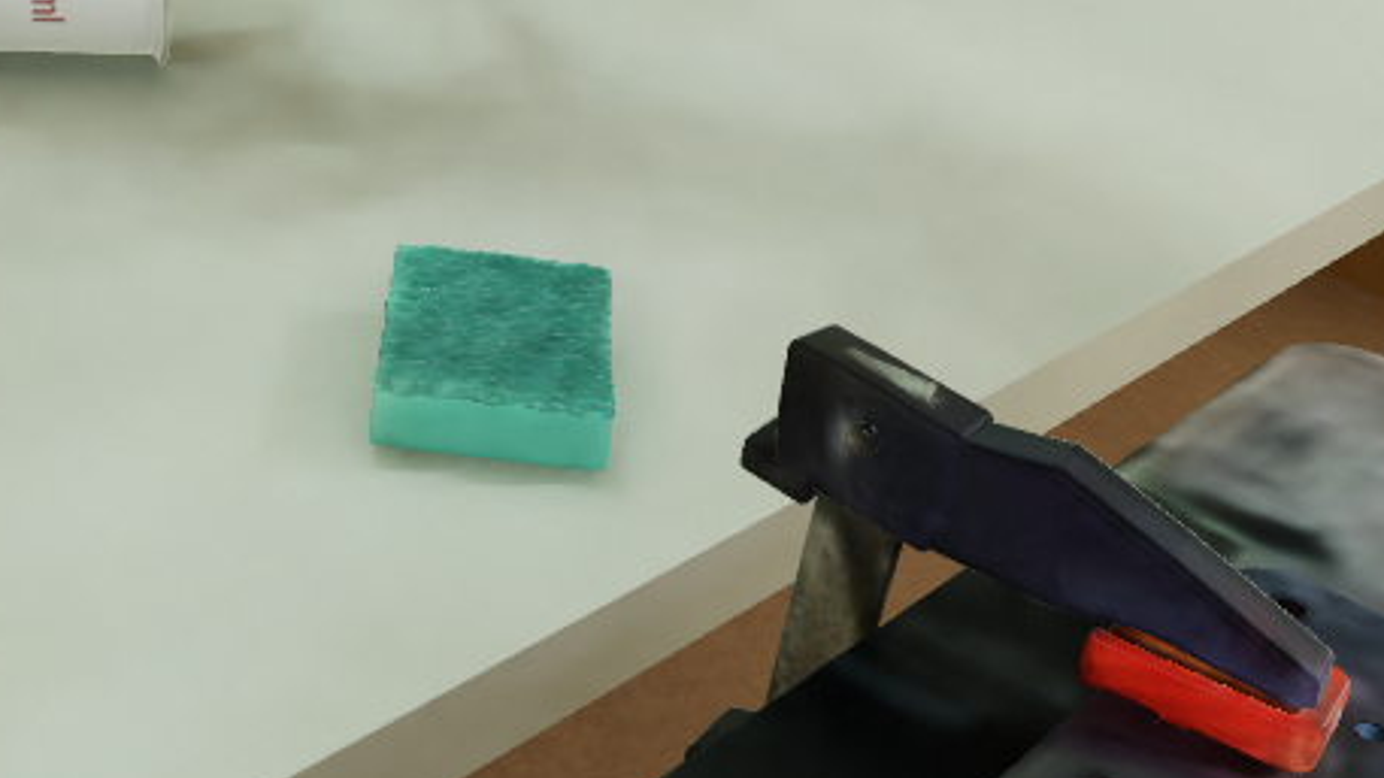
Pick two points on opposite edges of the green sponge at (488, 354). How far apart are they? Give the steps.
Physical size: about 5.9 cm
Edges: (382, 343), (611, 368)
Size in pixels = sqrt((611 - 382)^2 + (368 - 343)^2) = 230 px
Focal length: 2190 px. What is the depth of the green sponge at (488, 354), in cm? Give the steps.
Depth = focal length * physical size / size in pixels = 2190 * 5.9 / 230 = 56.2 cm
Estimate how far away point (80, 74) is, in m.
0.715
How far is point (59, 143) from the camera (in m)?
0.667
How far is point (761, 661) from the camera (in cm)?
185.8
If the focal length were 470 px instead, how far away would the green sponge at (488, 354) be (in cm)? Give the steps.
Depth = focal length * physical size / size in pixels = 470 * 5.9 / 230 = 12.1 cm
